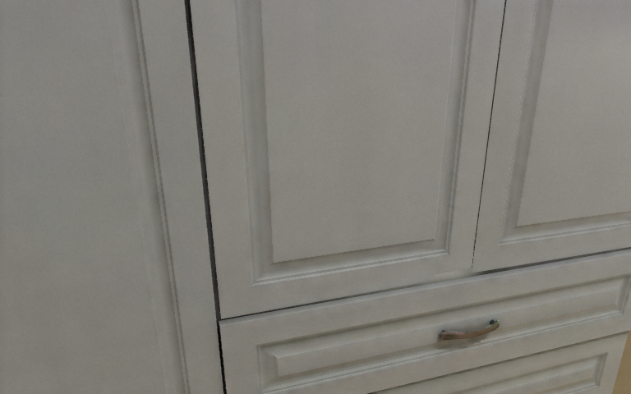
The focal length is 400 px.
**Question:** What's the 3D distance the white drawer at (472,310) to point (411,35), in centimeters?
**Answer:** 44.6

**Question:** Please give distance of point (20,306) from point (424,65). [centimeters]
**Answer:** 56.5

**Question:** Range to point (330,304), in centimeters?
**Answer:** 58.0

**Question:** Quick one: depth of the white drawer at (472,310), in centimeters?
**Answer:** 66.5

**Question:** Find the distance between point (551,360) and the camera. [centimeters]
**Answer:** 76.7

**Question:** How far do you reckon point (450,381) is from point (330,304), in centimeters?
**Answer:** 30.0

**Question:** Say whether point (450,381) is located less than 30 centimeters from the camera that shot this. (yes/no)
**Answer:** No.

